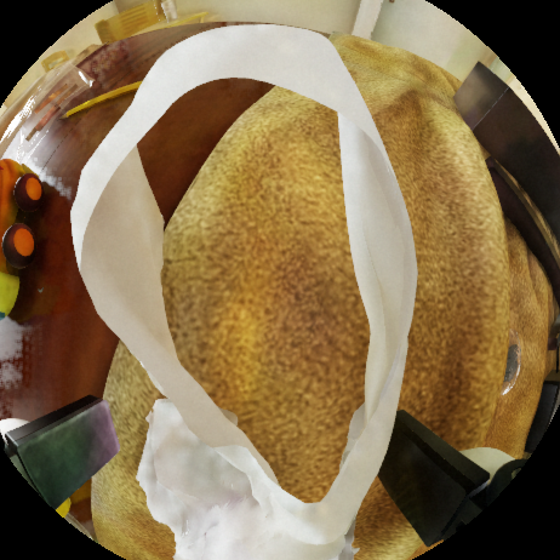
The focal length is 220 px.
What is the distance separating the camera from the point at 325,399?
7.3 centimetres

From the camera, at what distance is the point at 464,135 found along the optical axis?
0.086 meters

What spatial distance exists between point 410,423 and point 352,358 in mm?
37

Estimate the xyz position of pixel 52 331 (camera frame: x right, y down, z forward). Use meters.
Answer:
(-0.130, 0.031, 0.074)

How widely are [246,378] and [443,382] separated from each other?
0.086 metres

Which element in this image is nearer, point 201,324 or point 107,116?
point 201,324

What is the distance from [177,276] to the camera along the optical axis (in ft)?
0.257

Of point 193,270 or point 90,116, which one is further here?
point 90,116

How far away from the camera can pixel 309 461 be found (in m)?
0.067

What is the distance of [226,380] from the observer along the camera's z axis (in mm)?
71

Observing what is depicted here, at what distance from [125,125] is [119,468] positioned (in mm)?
131

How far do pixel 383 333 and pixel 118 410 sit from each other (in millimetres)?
104

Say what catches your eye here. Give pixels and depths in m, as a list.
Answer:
- white napkin (184,447): 0.047 m
- yellow pencil (127,90): 0.103 m
- orange toy car (35,196): 0.073 m

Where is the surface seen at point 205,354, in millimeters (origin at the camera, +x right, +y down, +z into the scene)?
(-26, 27, 71)

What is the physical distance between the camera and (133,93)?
0.107m

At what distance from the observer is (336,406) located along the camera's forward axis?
0.073m

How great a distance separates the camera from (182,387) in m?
0.015
